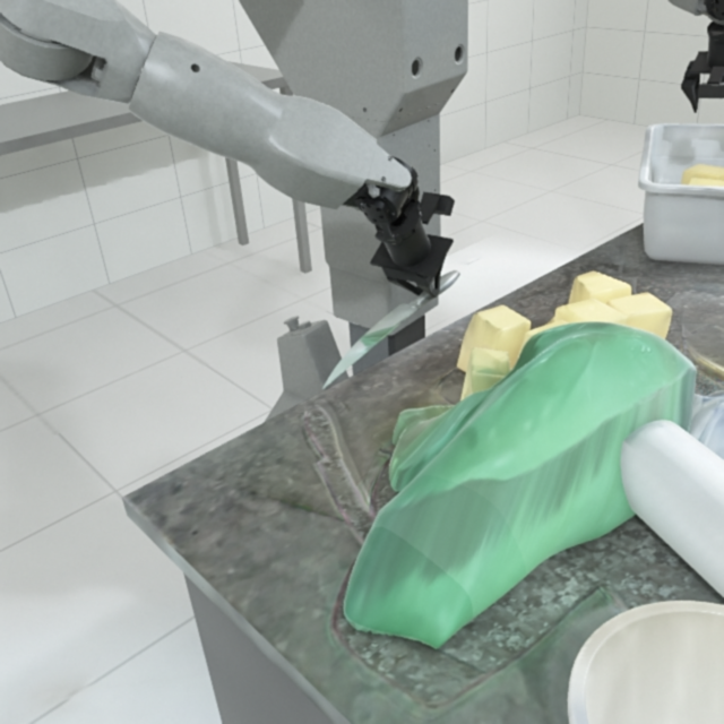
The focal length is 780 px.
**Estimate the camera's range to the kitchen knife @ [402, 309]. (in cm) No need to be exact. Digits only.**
113

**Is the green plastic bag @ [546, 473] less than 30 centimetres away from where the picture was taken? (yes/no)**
No.

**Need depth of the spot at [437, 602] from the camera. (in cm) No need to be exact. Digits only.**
75

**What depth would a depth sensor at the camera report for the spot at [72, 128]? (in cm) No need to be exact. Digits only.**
268

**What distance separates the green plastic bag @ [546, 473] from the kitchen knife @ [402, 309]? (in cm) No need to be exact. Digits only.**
41

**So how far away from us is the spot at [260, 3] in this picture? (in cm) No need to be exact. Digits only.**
135

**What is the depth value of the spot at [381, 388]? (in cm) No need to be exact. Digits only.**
115

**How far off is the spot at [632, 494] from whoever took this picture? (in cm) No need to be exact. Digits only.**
84

